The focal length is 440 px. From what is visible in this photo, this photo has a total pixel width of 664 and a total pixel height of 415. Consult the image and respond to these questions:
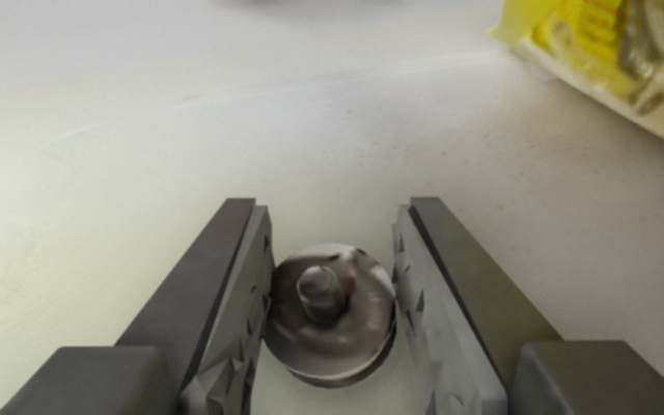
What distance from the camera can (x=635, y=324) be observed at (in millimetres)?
91

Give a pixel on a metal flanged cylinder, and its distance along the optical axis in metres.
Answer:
[324,350], 0.060 metres

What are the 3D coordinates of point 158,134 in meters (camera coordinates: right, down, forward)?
(-0.055, -0.023, 0.137)

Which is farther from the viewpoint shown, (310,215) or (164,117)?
(164,117)

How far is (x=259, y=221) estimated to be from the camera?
0.060 metres

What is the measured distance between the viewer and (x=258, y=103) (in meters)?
0.151

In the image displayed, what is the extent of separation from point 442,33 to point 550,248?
0.124 metres

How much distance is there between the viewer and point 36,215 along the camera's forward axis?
11.2 centimetres

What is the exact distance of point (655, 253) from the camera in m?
0.105

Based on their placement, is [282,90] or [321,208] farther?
[282,90]

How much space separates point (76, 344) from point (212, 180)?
0.173 feet

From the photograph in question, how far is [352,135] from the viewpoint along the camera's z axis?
0.138m

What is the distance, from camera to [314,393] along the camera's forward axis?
8.0 centimetres

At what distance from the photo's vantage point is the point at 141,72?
16.5 centimetres

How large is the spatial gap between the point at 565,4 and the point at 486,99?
1.61 inches

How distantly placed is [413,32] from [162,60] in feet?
0.351

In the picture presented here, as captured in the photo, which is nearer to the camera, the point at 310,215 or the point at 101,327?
the point at 101,327

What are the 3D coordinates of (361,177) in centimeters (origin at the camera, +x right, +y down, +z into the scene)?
(0.8, -0.8, 12.3)
